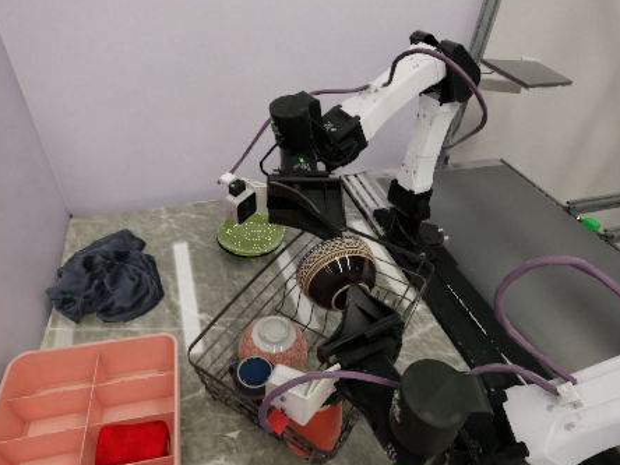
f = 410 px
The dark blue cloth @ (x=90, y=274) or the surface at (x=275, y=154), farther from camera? the surface at (x=275, y=154)
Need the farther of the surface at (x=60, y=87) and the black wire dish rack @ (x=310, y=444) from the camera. the surface at (x=60, y=87)
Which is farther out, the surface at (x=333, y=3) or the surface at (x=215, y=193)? the surface at (x=215, y=193)
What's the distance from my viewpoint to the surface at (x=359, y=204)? 109.3 centimetres
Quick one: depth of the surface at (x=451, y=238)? 100.7 centimetres
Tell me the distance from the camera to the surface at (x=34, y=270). 71.7 centimetres
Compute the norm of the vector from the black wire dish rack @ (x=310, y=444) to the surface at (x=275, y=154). 76.5 centimetres
